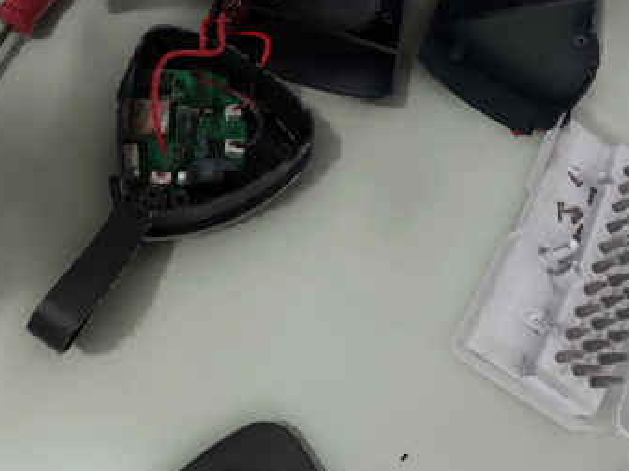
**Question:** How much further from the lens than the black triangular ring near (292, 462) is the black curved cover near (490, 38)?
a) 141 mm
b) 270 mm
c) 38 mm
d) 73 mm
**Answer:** c) 38 mm

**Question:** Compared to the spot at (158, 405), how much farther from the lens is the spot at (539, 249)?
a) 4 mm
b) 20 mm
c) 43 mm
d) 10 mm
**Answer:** c) 43 mm

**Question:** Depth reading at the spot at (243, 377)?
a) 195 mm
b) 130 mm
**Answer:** a) 195 mm

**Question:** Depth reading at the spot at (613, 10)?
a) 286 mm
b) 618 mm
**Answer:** a) 286 mm

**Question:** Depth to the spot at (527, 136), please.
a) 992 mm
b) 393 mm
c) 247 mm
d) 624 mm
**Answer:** c) 247 mm

